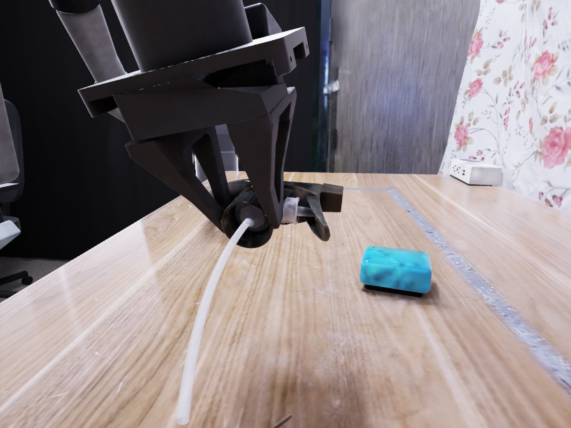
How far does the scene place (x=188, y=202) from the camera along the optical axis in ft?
2.30

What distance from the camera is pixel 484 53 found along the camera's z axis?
3.131ft

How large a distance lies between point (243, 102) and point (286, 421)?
0.591 feet

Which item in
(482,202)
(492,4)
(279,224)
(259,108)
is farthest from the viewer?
(492,4)

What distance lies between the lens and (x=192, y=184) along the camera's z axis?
19.0 cm

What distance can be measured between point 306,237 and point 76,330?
0.30 metres

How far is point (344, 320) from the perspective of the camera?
305 mm

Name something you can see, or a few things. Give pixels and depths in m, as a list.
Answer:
- black spray nozzle (253, 221): 0.215 m
- white power socket box (475, 168): 0.835 m
- small turquoise block (381, 265): 0.341 m

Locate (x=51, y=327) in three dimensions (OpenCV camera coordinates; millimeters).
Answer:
(-197, 96, 294)

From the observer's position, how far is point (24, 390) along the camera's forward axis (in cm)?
22.8

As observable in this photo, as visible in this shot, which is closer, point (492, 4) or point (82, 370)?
point (82, 370)

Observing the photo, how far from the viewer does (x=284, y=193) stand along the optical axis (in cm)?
22.5

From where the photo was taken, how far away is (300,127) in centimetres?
210.9

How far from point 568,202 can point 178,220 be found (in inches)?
26.96

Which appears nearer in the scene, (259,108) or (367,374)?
(259,108)

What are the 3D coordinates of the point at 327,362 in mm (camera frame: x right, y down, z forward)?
(30, 108, 254)

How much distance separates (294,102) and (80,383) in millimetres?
230

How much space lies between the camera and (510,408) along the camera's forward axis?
21.5cm
